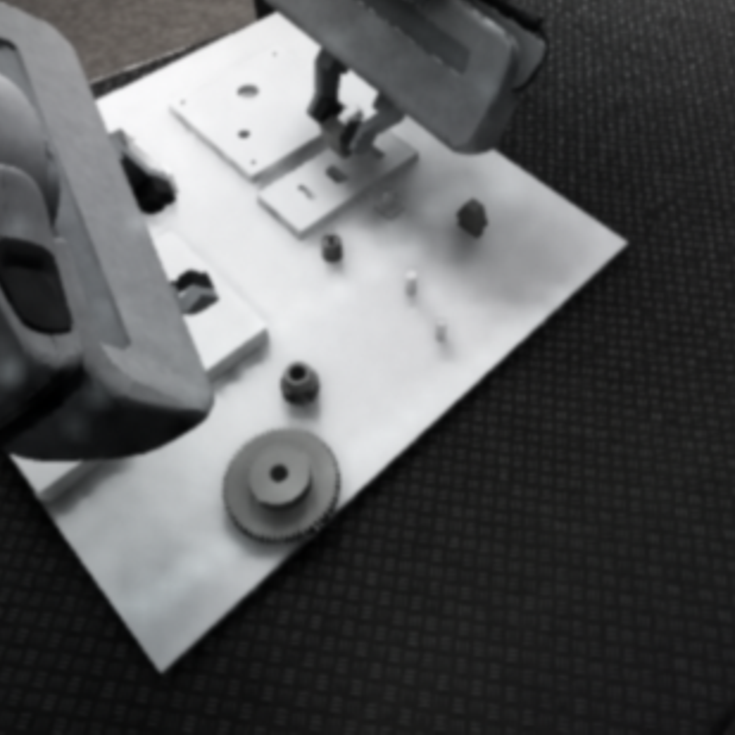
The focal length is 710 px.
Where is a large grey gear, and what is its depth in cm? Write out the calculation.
Pixel: (269, 522)
Opposite edges: (228, 513), (334, 459)
Apparent span = sqrt((334 - 228)^2 + (513 - 459)^2) = 119 px
Actual span: about 6.1 cm
Distance from the camera = focal length * actual span / apparent span = 710 * 6.1 / 119 = 36.4 cm
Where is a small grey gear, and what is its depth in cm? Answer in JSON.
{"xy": [296, 379], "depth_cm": 42.6}
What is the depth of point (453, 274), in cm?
48.5
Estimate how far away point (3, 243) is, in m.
0.207
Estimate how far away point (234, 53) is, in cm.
61.5
